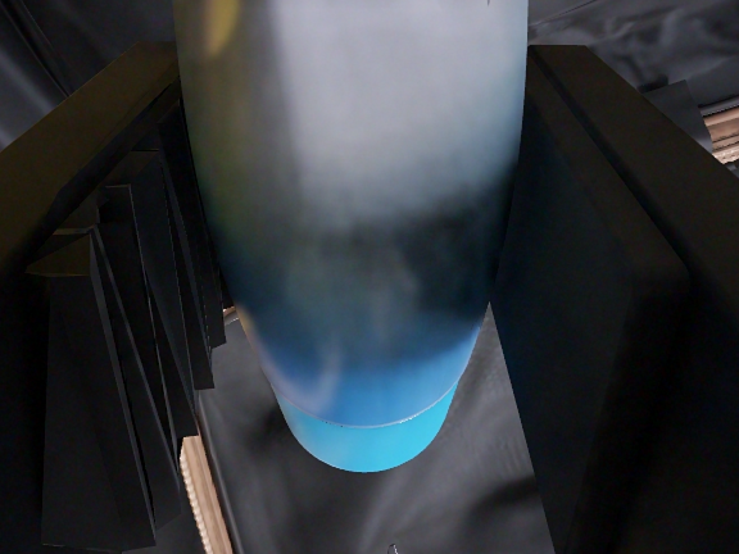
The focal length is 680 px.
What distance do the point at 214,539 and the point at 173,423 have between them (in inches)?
10.09

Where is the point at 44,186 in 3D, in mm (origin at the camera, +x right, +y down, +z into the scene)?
(-21, -6, 44)

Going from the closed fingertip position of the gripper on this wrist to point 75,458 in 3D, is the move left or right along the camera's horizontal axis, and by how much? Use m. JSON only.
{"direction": "left", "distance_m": 0.017}

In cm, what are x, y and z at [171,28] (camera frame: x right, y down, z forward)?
(-6.3, -7.8, 21.4)

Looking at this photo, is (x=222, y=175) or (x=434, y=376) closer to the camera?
(x=222, y=175)

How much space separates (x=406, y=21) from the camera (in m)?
0.028

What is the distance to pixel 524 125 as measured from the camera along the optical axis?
0.211ft

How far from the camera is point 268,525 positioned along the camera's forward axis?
30.2cm

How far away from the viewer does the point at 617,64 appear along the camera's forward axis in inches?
10.45

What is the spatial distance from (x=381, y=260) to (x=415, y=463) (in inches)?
10.43

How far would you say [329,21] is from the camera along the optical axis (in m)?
0.024

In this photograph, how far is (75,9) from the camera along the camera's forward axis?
0.187 meters

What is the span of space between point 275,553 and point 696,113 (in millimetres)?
251

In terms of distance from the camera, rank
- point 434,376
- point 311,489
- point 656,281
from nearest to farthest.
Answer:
point 656,281
point 434,376
point 311,489

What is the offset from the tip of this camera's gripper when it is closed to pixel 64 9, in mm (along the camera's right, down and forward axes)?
(-83, -60, 104)

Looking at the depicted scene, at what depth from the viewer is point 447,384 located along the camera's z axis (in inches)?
3.33

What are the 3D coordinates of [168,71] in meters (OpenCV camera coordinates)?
(-0.019, -0.020, 0.064)

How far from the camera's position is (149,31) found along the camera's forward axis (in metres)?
0.208

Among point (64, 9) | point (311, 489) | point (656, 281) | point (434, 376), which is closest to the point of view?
point (656, 281)

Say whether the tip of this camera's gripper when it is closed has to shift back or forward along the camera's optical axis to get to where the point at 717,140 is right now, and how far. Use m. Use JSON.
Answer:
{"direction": "forward", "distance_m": 0.176}

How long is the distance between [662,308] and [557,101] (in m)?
0.029

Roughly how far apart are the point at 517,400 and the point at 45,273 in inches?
1.77

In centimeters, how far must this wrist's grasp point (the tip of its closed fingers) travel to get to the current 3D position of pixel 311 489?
24.3

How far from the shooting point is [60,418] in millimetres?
40

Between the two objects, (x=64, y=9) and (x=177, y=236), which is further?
(x=64, y=9)
